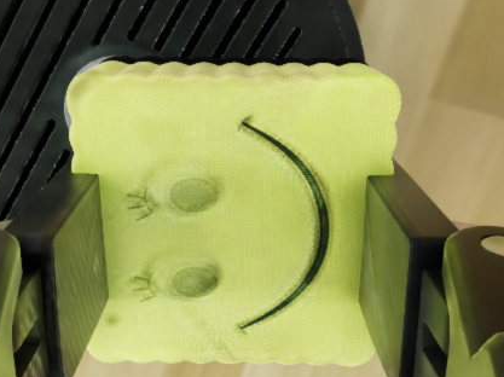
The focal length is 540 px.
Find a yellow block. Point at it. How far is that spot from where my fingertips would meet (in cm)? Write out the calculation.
Where the fingertips would meet: at (232, 202), depth ≈ 10.2 cm
Yellow block: at (171, 156), depth ≈ 8.3 cm
Ahead = object depth - fingertip depth = 8.3 - 10.2 = -1.9 cm
Right of the fingertips ≈ -0.9 cm
Down from the fingertips ≈ -0.9 cm
Distance = √(ahead² + right² + down²) = √((-1.9)² + (-0.9)² + (-0.9)²) = 2.3 cm
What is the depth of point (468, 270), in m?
0.049
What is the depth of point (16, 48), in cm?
12.7
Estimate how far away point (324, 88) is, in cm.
8.0
